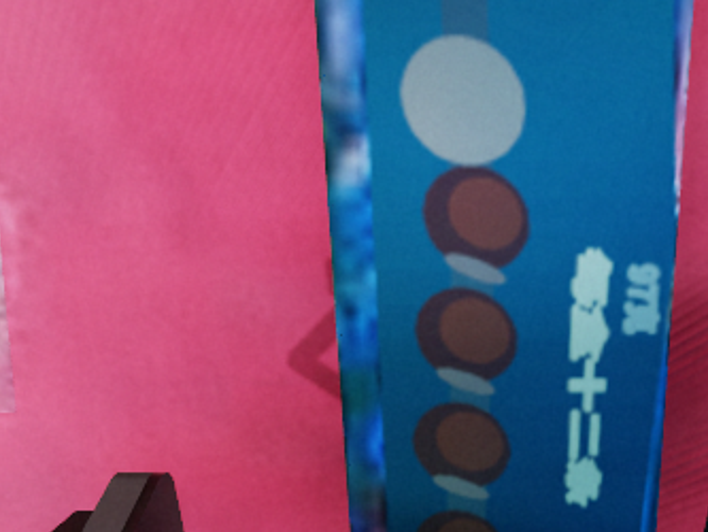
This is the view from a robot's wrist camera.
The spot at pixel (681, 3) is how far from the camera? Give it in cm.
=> Approximately 10.6 centimeters.
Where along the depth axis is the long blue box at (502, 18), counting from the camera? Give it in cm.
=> 10.9 centimeters.
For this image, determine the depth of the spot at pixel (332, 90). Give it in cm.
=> It's roughly 11.4 centimeters from the lens.
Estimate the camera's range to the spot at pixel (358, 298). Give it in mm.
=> The camera is 121 millimeters from the spot at pixel (358, 298).
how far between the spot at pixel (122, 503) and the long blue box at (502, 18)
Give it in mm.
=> Roughly 80 millimeters.
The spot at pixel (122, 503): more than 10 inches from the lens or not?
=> No
